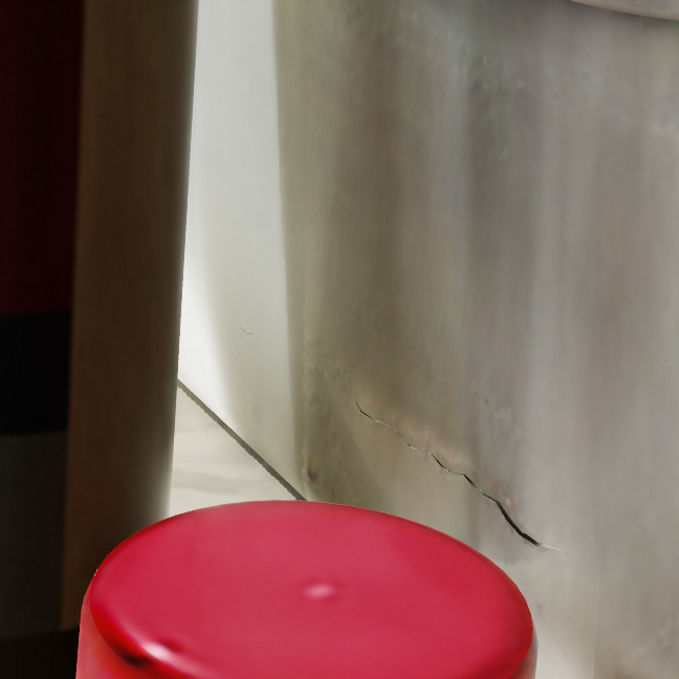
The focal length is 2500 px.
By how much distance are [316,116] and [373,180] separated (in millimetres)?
17

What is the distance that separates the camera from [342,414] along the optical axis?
0.379 m

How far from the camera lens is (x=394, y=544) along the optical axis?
308mm

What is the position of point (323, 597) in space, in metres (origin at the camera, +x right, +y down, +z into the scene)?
(-0.002, 0.030, 0.295)

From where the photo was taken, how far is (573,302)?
315 mm

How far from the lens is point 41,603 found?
0.331 metres

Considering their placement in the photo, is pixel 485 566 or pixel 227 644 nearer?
pixel 227 644

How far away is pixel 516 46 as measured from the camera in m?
0.307

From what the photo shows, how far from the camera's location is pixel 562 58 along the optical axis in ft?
0.990

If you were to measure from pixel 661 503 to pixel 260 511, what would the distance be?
0.053 metres

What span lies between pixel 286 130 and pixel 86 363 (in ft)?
0.220

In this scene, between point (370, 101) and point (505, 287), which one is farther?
point (370, 101)

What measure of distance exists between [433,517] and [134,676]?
8.9cm

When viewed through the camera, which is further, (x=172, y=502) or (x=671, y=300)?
(x=172, y=502)

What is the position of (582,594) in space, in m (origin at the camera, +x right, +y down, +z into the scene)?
(0.032, 0.034, 0.333)

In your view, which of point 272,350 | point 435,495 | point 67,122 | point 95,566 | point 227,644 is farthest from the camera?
point 272,350

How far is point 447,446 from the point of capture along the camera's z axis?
1.145 ft

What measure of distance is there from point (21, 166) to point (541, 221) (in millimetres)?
65

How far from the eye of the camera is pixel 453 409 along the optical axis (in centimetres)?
34.5

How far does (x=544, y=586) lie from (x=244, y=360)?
0.089m

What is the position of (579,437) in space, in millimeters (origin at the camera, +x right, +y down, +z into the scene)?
(31, 13, 323)

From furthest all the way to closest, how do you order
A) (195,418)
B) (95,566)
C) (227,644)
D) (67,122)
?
(195,418) > (95,566) > (67,122) > (227,644)

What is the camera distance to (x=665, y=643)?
1.098 feet
